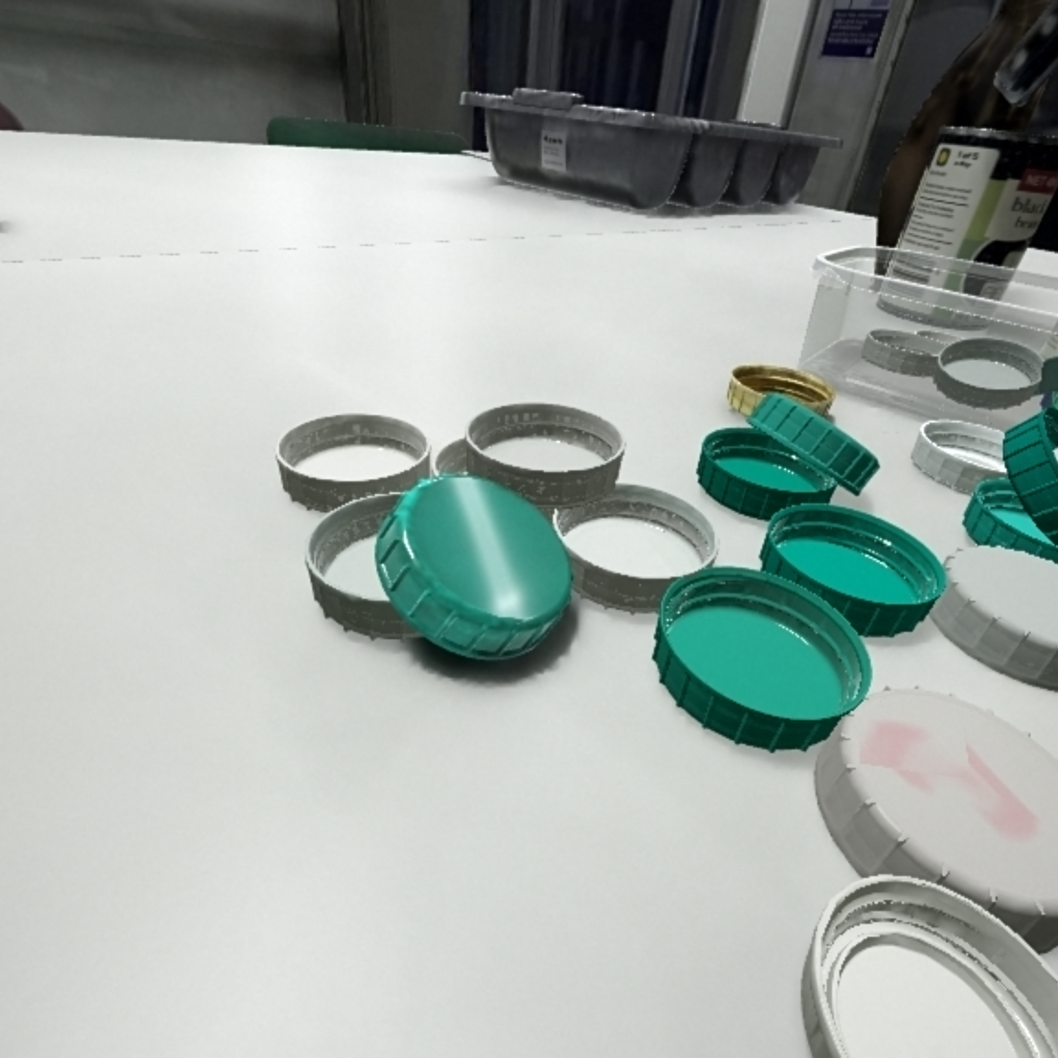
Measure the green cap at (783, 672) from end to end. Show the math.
Actual size ≈ 3.9 cm
Endpoints: (659, 610), (855, 708)
Size in the image = sqrt((855 - 659)^2 + (708 - 610)^2) = 219 px
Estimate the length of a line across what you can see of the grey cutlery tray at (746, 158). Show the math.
Actual size ≈ 10.8 cm
Endpoints: (638, 209), (653, 112)
Size in the image = sqrt((653 - 638)^2 + (209 - 112)^2) = 98 px
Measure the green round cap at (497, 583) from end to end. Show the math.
Actual size ≈ 3.8 cm
Endpoints: (393, 510), (555, 624)
Size in the image = sqrt((555 - 393)^2 + (624 - 510)^2) = 198 px
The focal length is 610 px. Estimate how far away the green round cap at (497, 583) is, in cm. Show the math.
Distance = focal length * actual size / size in the image = 610 * 3.8 / 198 = 11.7 cm
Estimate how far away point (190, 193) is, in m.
0.54
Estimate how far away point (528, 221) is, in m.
0.60
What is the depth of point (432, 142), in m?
1.38
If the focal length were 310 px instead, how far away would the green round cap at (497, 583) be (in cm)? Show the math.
Distance = focal length * actual size / size in the image = 310 * 3.8 / 198 = 5.9 cm
